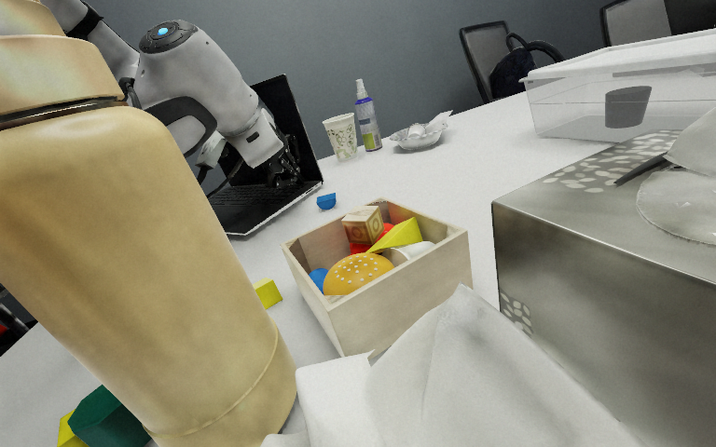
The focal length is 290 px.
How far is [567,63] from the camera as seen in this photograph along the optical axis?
534 millimetres

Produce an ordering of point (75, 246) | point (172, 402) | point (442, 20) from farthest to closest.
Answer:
point (442, 20) > point (172, 402) > point (75, 246)

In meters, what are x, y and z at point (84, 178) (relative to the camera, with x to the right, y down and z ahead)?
(-0.102, -0.017, 0.108)

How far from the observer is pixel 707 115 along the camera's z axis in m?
0.10

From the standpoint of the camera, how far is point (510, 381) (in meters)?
0.12

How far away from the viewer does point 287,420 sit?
20.1cm

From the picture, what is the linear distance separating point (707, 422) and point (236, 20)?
1949mm

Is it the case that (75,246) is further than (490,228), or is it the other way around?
(490,228)

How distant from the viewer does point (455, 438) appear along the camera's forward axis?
10.8 centimetres

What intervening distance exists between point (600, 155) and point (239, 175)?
79.6 centimetres

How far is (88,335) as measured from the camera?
12.6 cm

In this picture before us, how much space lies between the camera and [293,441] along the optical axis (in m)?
0.14

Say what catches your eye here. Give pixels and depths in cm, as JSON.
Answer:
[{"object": "wooden block", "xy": [360, 231], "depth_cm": 28.8}, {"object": "spray bottle", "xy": [367, 131], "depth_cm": 81.0}]

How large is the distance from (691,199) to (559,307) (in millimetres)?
55

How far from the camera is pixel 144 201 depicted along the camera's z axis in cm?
12.4

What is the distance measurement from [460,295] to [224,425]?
149mm

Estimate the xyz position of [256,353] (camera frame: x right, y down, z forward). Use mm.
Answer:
(-62, 79, 177)

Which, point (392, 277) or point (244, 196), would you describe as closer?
point (392, 277)
